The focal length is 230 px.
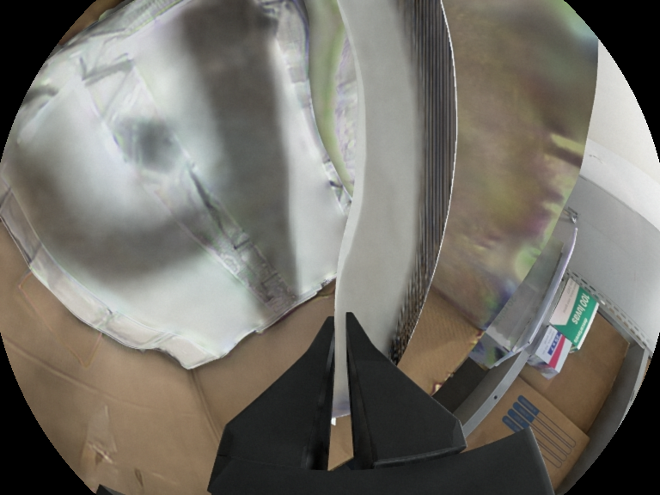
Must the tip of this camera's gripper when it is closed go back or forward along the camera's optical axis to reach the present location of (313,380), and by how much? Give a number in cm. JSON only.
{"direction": "back", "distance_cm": 5.3}

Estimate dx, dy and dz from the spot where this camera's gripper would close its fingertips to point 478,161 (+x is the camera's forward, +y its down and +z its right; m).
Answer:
(0.039, -0.104, 0.110)

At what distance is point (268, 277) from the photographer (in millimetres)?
315

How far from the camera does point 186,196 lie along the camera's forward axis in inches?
7.22

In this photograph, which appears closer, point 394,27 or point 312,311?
point 394,27

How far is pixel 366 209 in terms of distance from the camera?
0.142m

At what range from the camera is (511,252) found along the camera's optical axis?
0.166 m

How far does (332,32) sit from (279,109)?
0.095 meters

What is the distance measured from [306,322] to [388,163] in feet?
1.064

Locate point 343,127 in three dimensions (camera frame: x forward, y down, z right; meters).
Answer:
(0.214, -0.120, 0.013)

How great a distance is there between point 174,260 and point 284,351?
0.224 meters

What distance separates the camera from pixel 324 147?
261mm

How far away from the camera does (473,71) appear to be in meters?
0.101

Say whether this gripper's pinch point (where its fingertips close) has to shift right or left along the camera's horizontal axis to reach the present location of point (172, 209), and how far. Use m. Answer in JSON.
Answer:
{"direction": "left", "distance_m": 0.148}

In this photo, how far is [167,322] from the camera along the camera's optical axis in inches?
9.57

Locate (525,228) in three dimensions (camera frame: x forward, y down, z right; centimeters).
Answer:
(14.1, -1.5, 15.6)

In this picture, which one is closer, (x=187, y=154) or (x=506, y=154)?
(x=506, y=154)

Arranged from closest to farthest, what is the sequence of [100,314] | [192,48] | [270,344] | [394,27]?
[394,27] → [192,48] → [100,314] → [270,344]

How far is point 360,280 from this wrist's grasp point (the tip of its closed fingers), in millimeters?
50

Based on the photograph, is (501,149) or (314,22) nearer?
(501,149)

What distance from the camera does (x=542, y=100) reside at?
0.250ft

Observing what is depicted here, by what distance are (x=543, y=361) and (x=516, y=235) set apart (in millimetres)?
485

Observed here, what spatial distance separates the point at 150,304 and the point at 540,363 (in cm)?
75.7

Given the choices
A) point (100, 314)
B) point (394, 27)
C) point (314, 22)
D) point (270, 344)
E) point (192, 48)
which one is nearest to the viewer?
point (394, 27)

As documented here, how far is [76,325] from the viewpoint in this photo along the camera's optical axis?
0.151 meters

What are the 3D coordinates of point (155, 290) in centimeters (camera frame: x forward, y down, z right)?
(19.9, 4.5, -18.5)

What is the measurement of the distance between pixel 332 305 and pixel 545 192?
329mm
